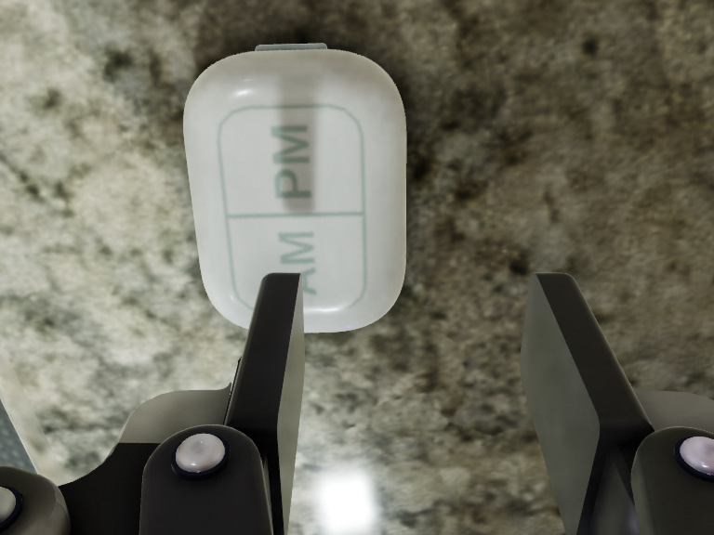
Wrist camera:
**closer one? the white case seen at (330, 181) / the spot at (556, 279)**
The spot at (556, 279)

**depth from camera for the spot at (451, 295)
No need to be exact.**
0.16 m

**From the camera's point of view, is the spot at (457, 310) or the spot at (618, 55) farther away?**
The spot at (457, 310)

